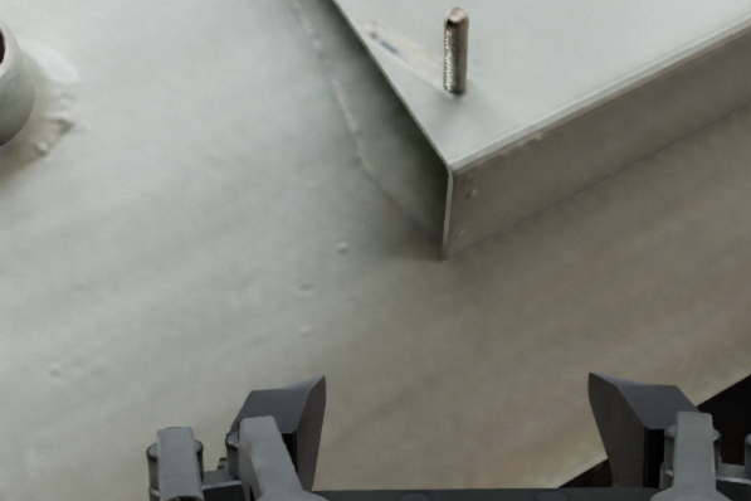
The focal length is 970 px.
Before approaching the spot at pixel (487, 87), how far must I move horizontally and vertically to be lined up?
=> 0.9 cm right, 7.0 cm up
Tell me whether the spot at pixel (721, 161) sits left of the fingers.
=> no
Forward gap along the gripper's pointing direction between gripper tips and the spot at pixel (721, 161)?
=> approx. 8.3 cm
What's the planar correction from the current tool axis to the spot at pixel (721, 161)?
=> 8.8 cm right, 4.6 cm up
